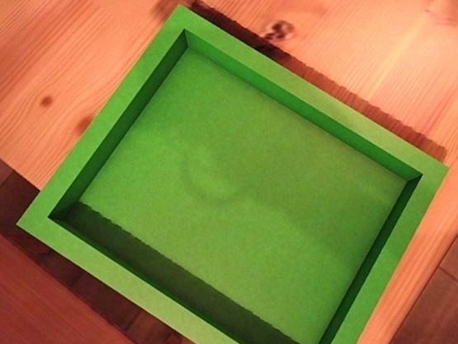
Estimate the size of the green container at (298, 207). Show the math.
Actual size ≈ 35.6 cm
Edge pixels: (101, 109), (382, 295)
Apparent size = √((382 - 101)² + (295 - 109)²) = 337 px
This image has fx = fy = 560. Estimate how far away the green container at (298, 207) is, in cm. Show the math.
Distance from the camera = focal length × actual size / apparent size = 560 × 35.6 / 337 = 59.2 cm
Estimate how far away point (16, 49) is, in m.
0.682
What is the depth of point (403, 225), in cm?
59.5
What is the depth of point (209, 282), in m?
0.623
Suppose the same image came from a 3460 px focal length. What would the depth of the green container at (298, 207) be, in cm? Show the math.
Distance from the camera = focal length × actual size / apparent size = 3460 × 35.6 / 337 = 365.5 cm
